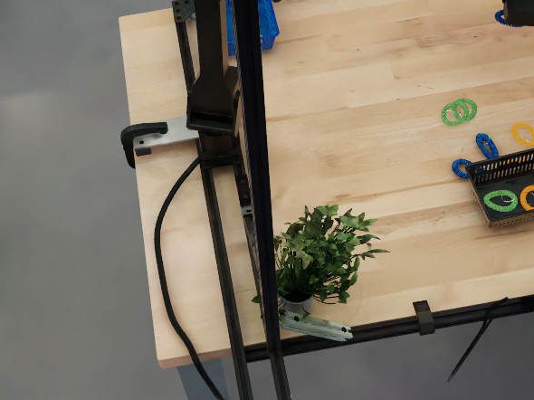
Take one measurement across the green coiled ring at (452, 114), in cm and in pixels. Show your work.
True span ≈ 4.7 cm
Edge pixels: (441, 114), (468, 114)
Apparent span = 468 − 441 = 27 px
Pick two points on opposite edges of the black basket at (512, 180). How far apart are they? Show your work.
True span ≈ 11.3 cm
Edge pixels: (515, 152), (531, 217)
Apparent span = √((531 − 515)² + (217 − 152)²) = 67 px
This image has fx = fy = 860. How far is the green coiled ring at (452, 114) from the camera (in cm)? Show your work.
Depth = focal length × true span ÷ apparent span = 860 × 4.7 ÷ 27 = 149.7 cm
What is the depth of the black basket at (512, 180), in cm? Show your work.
Depth = focal length × true span ÷ apparent span = 860 × 11.3 ÷ 67 = 145.0 cm
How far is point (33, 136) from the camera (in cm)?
264.8
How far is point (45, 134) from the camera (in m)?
2.648
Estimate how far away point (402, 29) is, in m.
1.664
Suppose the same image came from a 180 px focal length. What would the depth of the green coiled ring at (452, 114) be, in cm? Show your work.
Depth = focal length × true span ÷ apparent span = 180 × 4.7 ÷ 27 = 31.3 cm
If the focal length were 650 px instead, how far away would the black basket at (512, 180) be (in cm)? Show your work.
Depth = focal length × true span ÷ apparent span = 650 × 11.3 ÷ 67 = 109.6 cm
